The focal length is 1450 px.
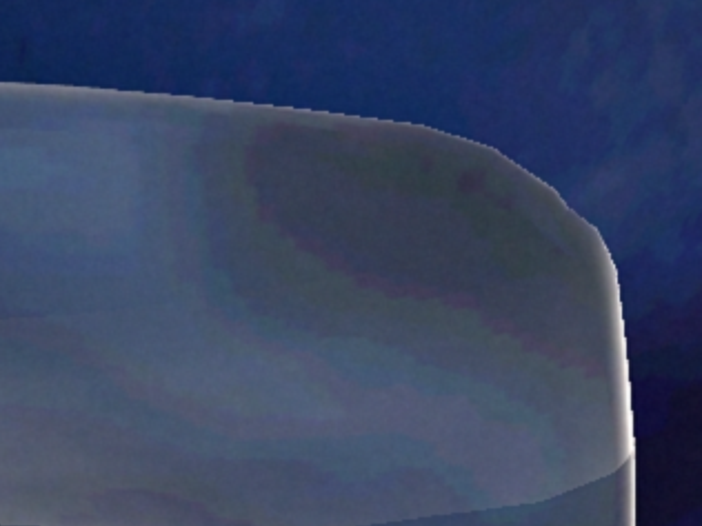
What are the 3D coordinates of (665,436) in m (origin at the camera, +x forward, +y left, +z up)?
(0.152, -0.033, -0.018)

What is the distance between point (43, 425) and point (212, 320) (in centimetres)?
2.4

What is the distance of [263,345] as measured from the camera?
0.106 metres

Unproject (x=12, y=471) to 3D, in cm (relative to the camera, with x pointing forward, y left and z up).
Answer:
(12.9, 2.9, -1.8)

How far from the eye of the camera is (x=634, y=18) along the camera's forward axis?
118 mm

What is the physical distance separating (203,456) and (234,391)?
0.035 ft

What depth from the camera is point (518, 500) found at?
0.122m

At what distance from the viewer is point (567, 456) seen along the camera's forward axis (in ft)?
0.387

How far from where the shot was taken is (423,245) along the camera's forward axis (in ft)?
0.321

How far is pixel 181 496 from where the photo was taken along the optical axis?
0.126m

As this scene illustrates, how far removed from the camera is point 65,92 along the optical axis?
103 mm

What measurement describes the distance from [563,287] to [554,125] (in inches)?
0.97

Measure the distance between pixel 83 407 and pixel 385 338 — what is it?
26 mm

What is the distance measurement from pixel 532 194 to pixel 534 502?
36 millimetres

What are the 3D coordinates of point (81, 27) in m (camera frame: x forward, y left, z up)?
(0.111, 0.020, 0.018)

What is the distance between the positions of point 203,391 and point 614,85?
4.2 cm

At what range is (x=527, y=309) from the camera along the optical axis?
0.103 metres

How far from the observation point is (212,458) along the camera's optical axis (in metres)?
0.120
